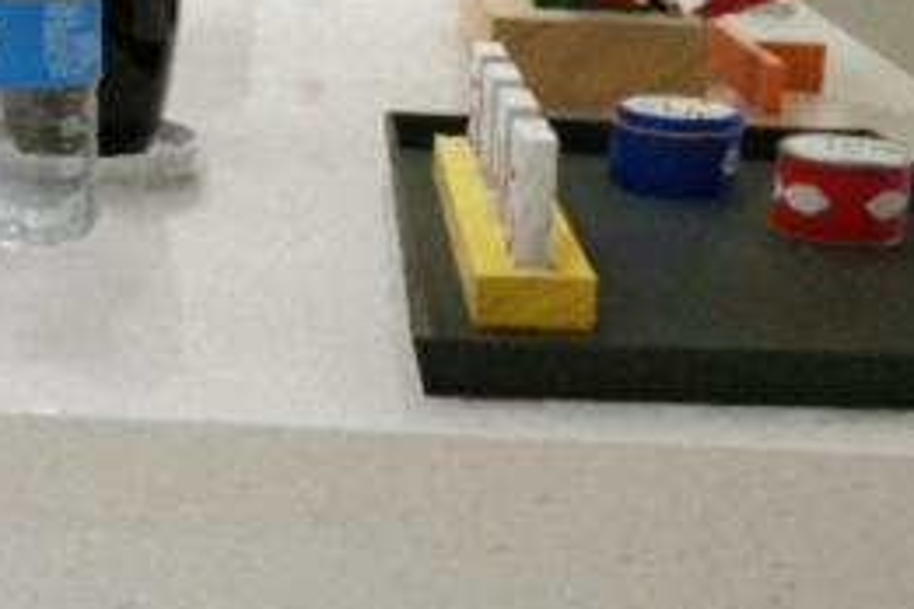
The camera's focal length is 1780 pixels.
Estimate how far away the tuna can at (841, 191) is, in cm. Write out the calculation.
Physical span ≈ 5.3 cm
Endpoints: (773, 184), (906, 199)
Span in the image = √((906 - 773)² + (199 - 184)²) = 134 px
Depth = focal length · physical span / span in the image = 1780 · 5.3 / 134 = 70.4 cm
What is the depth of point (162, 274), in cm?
64.5
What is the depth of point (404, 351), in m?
0.575
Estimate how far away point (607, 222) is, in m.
0.735
